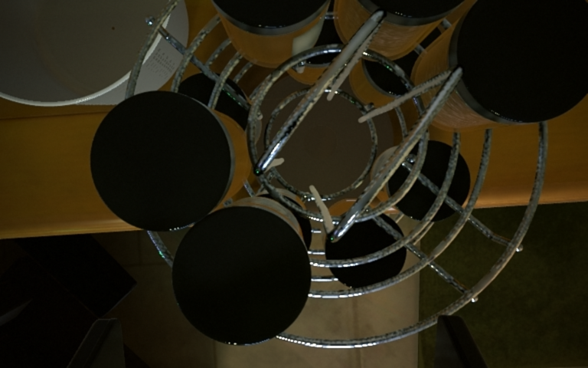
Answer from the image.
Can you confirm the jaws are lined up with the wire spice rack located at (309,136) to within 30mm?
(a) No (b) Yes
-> b
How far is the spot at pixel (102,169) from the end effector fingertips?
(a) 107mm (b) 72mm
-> b
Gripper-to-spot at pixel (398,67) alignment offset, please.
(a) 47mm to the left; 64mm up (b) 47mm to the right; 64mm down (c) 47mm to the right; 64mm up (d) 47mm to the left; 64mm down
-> c
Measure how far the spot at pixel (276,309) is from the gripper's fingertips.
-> 9mm
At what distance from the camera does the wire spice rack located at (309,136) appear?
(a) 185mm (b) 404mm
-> b
